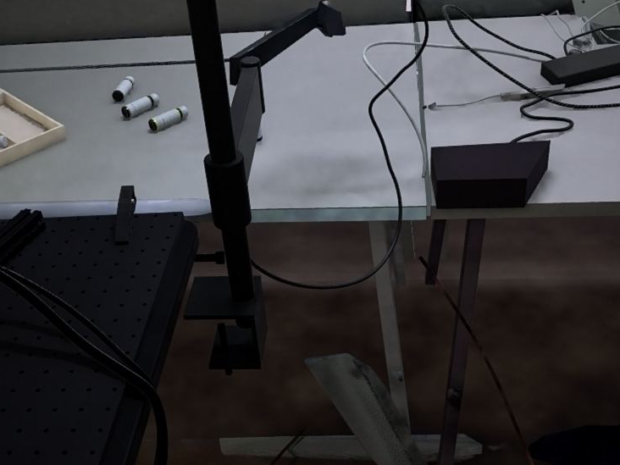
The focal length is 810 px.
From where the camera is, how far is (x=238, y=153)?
0.91 metres

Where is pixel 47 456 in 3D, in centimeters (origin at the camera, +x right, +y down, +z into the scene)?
(-26.8, 22.9, 81.7)

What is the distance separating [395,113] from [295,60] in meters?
0.34

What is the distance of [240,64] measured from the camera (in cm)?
113.1

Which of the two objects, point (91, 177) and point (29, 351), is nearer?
point (29, 351)

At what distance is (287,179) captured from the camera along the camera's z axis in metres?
1.32

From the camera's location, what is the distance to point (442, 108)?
1.50m

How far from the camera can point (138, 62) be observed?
5.902 ft

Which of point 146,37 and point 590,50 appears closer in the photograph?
point 590,50

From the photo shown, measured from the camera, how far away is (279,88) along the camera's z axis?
1625 mm

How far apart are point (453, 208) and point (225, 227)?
420 mm

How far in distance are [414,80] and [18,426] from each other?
1045 millimetres

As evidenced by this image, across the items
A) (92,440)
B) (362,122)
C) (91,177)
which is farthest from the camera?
(362,122)

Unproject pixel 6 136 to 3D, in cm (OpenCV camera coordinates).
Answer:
(-56.0, -17.7, 147.6)

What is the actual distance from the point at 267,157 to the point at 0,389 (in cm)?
63.6

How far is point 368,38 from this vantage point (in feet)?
5.94

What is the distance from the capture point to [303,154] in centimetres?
139.0

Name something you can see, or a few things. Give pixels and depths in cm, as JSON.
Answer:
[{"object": "dark box", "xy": [462, 182], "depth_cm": 119.0}]
